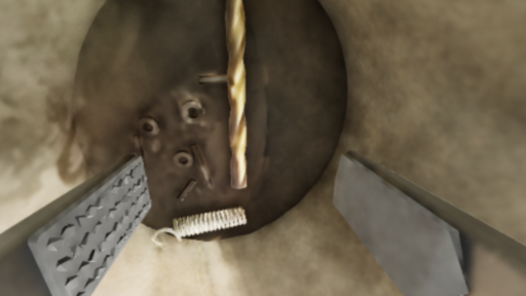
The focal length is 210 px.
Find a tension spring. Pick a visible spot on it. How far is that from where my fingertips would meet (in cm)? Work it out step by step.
Where the fingertips would meet: at (242, 181), depth ≈ 9.3 cm
Tension spring: at (221, 217), depth ≈ 14.0 cm
Ahead = object depth - fingertip depth = 14.0 - 9.3 = 4.7 cm
Right of the fingertips ≈ -1.3 cm
Down from the fingertips ≈ 2.8 cm
Straight-line distance = √(ahead² + right² + down²) = √(4.7² + (-1.3)² + 2.8²) = 5.6 cm
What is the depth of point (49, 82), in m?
0.095
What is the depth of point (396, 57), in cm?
9.4
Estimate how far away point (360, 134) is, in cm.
13.7
